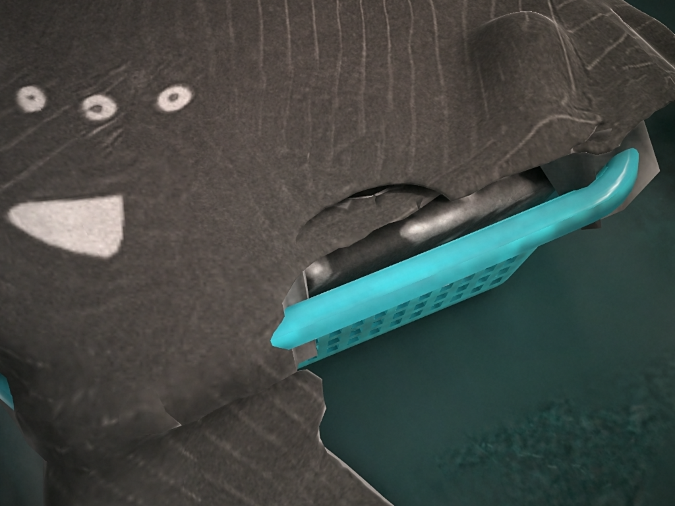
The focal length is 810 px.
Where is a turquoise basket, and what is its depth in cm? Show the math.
Position in the image: (489, 265)
Endpoints: (281, 347), (633, 184)
Size in pixels = sqrt((633 - 281)^2 + (347 - 184)^2) = 388 px
Physical size: about 14.6 cm
Depth = focal length * physical size / size in pixels = 810 * 14.6 / 388 = 30.5 cm
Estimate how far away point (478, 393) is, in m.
0.377
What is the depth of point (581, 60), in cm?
31.7
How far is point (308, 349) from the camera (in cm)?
29.5
